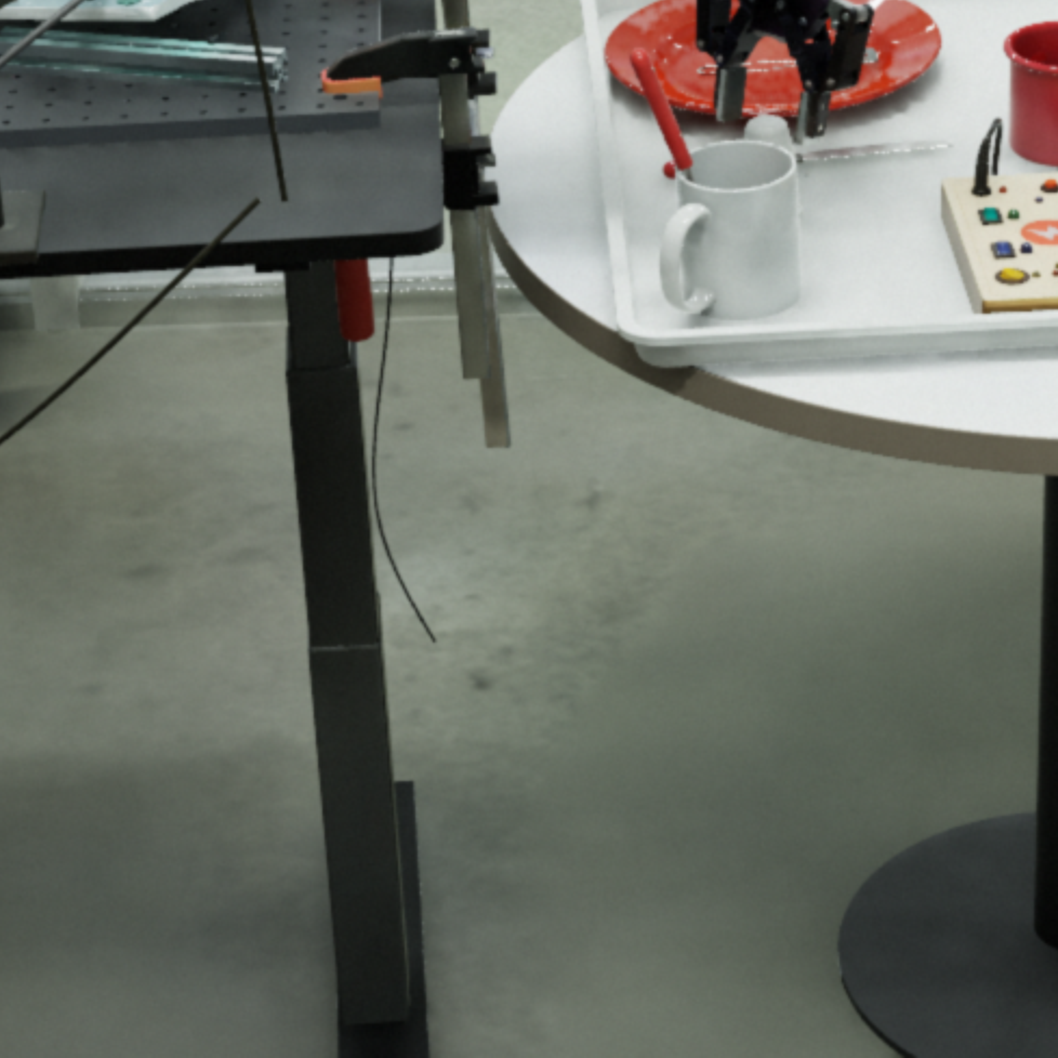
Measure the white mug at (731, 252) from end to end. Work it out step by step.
Physical span ≈ 12.4 cm
Endpoints: (731, 140), (731, 320)
Span in the image = 320 - 140 = 180 px
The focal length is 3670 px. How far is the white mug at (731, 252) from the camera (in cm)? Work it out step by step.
Distance from the camera = focal length * physical span / span in the image = 3670 * 12.4 / 180 = 252.8 cm
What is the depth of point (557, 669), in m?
3.451
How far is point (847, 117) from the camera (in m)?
2.724
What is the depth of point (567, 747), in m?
3.334
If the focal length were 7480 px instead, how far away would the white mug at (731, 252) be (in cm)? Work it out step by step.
Distance from the camera = focal length * physical span / span in the image = 7480 * 12.4 / 180 = 515.3 cm
